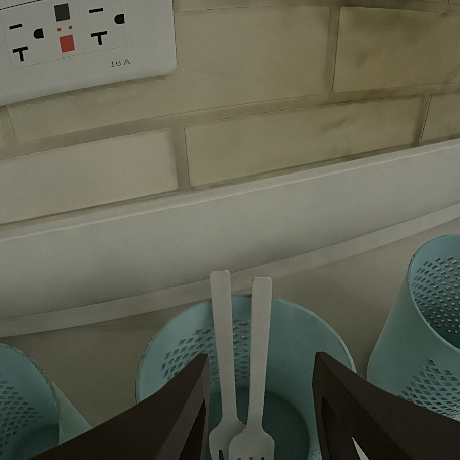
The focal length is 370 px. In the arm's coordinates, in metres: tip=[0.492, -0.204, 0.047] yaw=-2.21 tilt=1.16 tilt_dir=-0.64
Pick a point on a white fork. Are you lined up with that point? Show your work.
White fork: pixel (227, 433)
Where the gripper would land if it went straight down: (253, 453)
Gap right in the image ≈ -0.014 m
Gap up in the image ≈ 0.011 m
Image right, in the arm's axes = (cos(yaw), sin(yaw)) = (cos(-2.21), sin(-2.21)) = (-0.597, -0.803)
Image up, in the arm's axes = (-sin(yaw), cos(yaw)) = (0.803, -0.597)
Move = gap right × image right + gap up × image up = -0.014 × (-0.597, -0.803) + 0.011 × (0.803, -0.597) = (0.017, 0.005) m
New position = tip + move = (0.492, -0.204) + (0.017, 0.005) = (0.509, -0.199) m
Length of the move = √(0.017² + 0.005²) = 0.018 m
Lined up (within 0.02 m)? 0.018 < 0.02, so yes
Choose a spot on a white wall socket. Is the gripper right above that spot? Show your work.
White wall socket: pixel (52, 47)
Where the gripper would land if it went straight down: (253, 453)
Gap right in the image ≈ -0.106 m
Gap up in the image ≈ 0.127 m
Image right, in the arm's axes = (cos(yaw), sin(yaw)) = (cos(-2.21), sin(-2.21)) = (-0.597, -0.803)
Image up, in the arm's axes = (-sin(yaw), cos(yaw)) = (0.803, -0.597)
Move = gap right × image right + gap up × image up = -0.106 × (-0.597, -0.803) + 0.127 × (0.803, -0.597) = (0.165, 0.009) m
New position = tip + move = (0.492, -0.204) + (0.165, 0.009) = (0.657, -0.195) m
Length of the move = √(0.165² + 0.009²) = 0.165 m
Lined up (within 0.02 m)? 0.165 ≥ 0.02, so no
